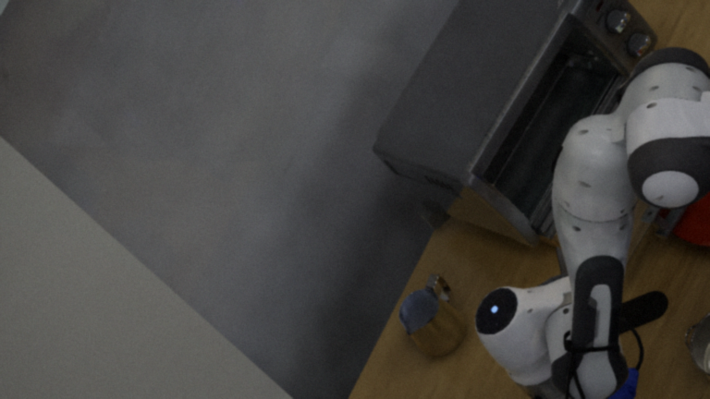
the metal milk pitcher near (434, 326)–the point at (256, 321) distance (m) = 0.35
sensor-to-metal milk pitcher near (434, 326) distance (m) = 4.26
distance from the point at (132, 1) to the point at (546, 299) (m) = 0.83
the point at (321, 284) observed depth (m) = 4.58
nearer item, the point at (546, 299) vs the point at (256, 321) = point at (546, 299)
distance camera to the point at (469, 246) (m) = 4.40
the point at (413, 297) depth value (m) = 4.31
